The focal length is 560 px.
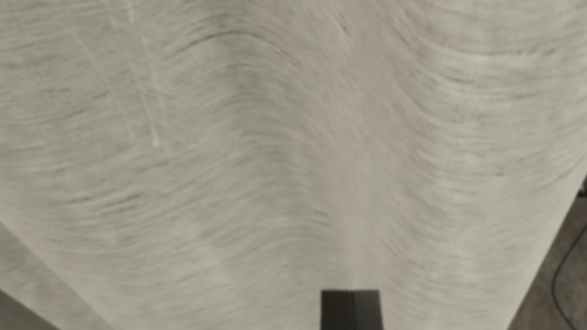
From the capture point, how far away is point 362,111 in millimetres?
201

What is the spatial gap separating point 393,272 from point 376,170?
0.074m

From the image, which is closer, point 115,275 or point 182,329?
point 115,275

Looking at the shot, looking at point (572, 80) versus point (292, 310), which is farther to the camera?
point (292, 310)

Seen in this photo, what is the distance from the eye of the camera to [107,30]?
0.234 m

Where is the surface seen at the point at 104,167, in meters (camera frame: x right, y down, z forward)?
(-0.096, 0.001, 0.295)

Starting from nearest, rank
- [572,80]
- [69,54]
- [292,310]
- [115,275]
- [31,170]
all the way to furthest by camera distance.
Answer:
[572,80] < [69,54] < [31,170] < [115,275] < [292,310]

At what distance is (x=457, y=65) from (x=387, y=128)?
5.2 cm

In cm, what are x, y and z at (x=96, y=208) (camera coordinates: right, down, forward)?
(-10.8, 2.4, 32.0)

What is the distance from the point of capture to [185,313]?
17.66 inches

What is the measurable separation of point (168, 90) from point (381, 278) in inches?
5.60

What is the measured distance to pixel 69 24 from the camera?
22.7cm

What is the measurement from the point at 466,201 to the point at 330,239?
213 millimetres

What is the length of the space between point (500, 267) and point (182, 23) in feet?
0.560

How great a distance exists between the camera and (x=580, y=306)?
1414 mm

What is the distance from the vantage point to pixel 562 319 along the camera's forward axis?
1.401 metres

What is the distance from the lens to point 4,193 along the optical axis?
0.313 m

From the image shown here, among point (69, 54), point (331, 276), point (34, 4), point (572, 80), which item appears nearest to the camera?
point (572, 80)

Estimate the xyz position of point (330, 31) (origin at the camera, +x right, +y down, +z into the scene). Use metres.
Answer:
(0.013, -0.047, 0.198)

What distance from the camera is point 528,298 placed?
144.0 centimetres

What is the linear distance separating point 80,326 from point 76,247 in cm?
47.2

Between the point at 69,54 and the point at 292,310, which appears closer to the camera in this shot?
the point at 69,54

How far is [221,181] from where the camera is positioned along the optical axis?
337 millimetres
